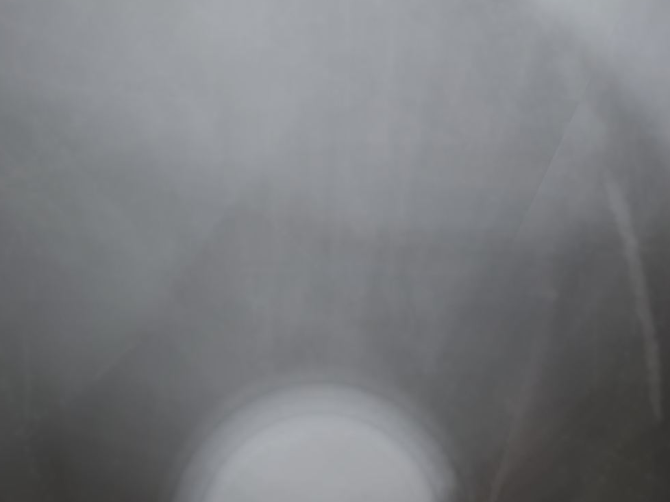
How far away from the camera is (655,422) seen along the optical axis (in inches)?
2.40

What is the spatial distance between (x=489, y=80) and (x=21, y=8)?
0.168ft

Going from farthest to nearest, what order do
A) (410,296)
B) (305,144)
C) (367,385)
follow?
(367,385) → (410,296) → (305,144)

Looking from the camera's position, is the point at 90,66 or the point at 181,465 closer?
the point at 90,66

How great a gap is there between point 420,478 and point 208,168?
9.0cm

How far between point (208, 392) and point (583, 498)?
7.5 cm

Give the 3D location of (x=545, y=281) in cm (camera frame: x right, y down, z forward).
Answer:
(2.9, 0.4, 8.0)

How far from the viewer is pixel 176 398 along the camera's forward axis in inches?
4.37

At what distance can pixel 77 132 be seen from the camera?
6.6 centimetres

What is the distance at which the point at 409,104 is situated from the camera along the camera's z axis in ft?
0.253

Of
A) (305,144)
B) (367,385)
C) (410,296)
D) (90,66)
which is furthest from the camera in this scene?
(367,385)

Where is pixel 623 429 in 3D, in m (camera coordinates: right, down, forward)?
(0.034, 0.021, 0.067)

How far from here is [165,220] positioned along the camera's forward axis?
84mm

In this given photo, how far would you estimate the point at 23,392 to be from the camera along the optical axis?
69 millimetres

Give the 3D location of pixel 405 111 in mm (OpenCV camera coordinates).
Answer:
(10, -19, 78)

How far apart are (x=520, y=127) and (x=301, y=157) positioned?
1.25 inches

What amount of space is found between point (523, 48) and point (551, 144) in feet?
0.039

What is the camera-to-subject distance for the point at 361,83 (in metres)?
0.076

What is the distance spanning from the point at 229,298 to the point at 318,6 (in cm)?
5.6

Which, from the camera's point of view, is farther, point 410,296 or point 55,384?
point 410,296

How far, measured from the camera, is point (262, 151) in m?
0.084

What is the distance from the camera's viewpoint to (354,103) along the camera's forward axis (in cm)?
7.9

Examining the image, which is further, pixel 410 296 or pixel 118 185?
pixel 410 296
